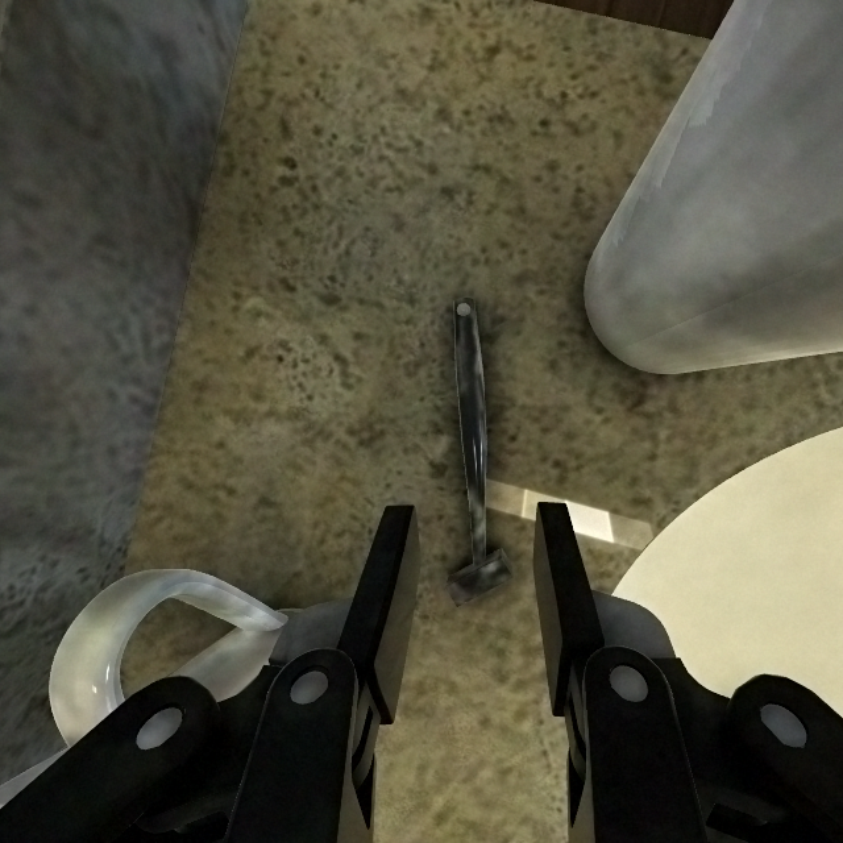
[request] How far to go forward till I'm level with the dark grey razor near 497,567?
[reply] 49 millimeters
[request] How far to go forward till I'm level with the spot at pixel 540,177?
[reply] 127 millimeters
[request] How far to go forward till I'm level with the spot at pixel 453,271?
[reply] 114 millimeters
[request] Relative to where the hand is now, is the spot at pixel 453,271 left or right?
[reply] left
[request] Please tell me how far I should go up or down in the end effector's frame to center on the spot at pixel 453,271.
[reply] up: 49 millimeters
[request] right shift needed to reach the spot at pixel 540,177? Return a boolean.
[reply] true
